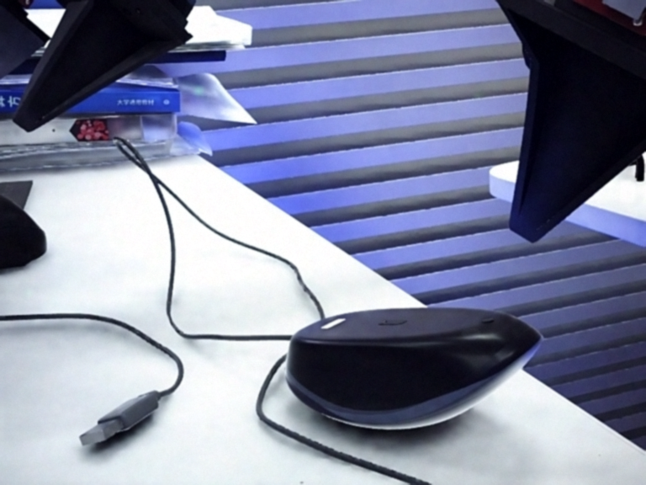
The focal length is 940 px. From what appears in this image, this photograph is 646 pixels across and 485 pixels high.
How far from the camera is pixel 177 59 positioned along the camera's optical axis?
0.902 metres

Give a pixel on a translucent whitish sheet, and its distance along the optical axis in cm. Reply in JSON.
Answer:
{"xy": [196, 99], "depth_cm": 91.3}

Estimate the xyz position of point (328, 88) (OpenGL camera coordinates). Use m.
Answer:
(0.007, 0.201, -1.237)

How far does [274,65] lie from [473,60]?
32.6 centimetres

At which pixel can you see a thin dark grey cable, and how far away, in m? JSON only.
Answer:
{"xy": [135, 413], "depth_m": 0.367}

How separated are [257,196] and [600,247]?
864mm

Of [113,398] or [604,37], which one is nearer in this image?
[604,37]

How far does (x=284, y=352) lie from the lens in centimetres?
44.4

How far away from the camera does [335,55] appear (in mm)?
1228

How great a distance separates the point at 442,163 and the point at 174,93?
607 mm

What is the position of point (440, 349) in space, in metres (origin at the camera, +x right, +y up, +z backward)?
(0.041, -0.037, -0.331)

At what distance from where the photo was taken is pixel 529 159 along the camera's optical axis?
271mm

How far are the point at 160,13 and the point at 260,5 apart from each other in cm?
85.5

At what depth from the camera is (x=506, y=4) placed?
232 millimetres

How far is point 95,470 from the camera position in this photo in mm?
346

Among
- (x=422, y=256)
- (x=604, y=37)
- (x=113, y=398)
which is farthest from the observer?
(x=422, y=256)

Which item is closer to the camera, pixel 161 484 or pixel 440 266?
pixel 161 484

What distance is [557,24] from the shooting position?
22.7 centimetres

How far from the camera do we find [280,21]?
119.1cm
